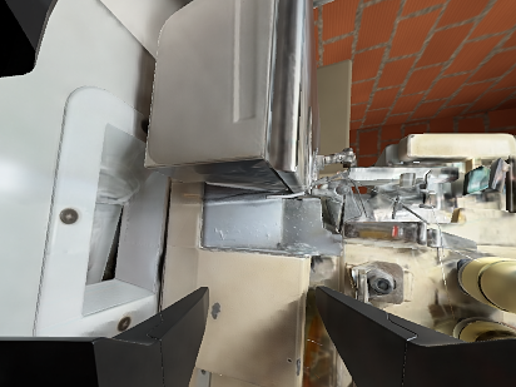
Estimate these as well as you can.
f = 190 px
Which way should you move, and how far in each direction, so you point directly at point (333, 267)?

4.4 centimeters to the right, then 1.1 centimeters up

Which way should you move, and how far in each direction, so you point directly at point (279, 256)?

1.1 centimeters to the right, then 2.0 centimeters up

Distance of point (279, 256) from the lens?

11.0 centimeters

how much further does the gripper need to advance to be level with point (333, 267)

1.5 centimeters

